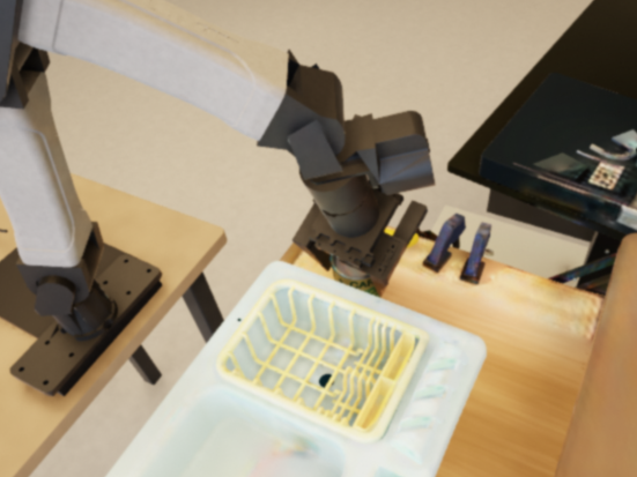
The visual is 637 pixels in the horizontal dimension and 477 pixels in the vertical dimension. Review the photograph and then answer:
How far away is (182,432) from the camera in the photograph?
0.526m

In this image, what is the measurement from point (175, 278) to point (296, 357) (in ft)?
0.834

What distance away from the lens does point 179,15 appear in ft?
1.401

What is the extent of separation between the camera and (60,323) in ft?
2.233

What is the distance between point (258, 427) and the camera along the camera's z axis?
565 millimetres

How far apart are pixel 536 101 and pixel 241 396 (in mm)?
782

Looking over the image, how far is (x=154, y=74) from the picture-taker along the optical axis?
0.433m

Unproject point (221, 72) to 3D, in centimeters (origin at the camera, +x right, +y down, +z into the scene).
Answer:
(-7.2, -12.4, 42.9)

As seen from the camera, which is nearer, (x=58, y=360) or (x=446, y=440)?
(x=446, y=440)

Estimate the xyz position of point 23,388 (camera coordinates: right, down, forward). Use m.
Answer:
(-0.351, 0.180, 0.685)

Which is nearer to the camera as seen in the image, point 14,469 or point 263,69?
point 263,69

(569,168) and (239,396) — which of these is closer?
(239,396)

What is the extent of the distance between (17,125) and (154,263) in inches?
14.16

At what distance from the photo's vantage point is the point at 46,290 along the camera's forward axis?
0.604 metres

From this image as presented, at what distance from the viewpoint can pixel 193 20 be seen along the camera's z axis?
1.418 feet

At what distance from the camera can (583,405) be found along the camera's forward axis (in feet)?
1.537

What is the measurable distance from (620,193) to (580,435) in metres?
0.508

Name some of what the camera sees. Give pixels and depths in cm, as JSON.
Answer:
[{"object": "black case", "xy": [622, 178], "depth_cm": 84.9}, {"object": "yellow dish rack", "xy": [399, 364], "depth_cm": 56.8}]
